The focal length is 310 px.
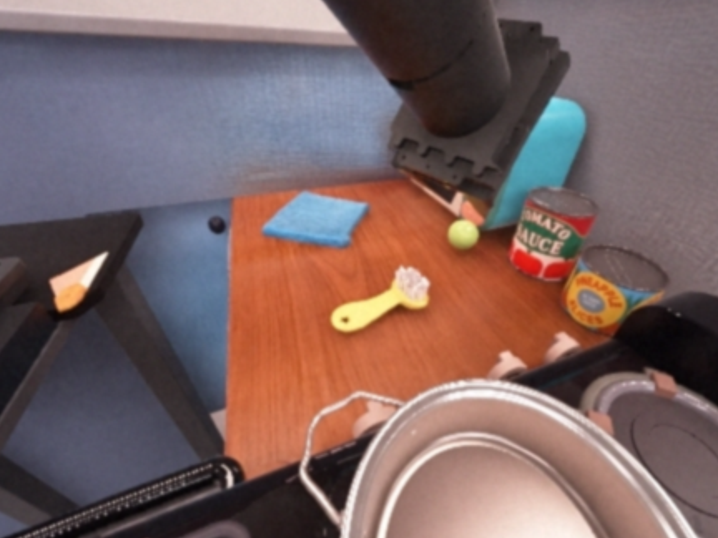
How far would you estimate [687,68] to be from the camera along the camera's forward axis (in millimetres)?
221

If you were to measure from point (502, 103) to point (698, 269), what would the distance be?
0.853ft

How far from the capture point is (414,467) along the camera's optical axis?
12.7 centimetres

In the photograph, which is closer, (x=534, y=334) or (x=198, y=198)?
(x=534, y=334)

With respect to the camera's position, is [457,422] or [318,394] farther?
[318,394]

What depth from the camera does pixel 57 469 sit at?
70.4 cm

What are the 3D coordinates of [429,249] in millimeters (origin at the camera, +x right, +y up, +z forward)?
(93, 24, 362)

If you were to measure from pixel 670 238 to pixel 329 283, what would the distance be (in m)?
0.332

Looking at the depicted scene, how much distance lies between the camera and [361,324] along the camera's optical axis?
0.267 meters

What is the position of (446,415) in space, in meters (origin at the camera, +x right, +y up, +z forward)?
(0.039, -0.060, 0.127)

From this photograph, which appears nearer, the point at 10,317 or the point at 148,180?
the point at 10,317

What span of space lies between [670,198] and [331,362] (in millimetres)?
339

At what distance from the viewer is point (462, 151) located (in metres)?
0.173

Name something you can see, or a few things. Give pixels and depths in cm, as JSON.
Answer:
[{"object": "tomato sauce can", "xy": [537, 249], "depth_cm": 29.6}, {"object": "silver pot", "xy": [441, 523], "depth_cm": 11.3}, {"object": "blue cloth", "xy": [323, 216], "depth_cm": 41.2}, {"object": "yellow brush", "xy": [409, 296], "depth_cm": 27.8}]

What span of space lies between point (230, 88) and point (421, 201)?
0.948 feet

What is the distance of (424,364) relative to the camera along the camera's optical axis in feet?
0.785

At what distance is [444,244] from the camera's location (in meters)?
0.370

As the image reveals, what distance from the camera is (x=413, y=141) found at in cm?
19.7
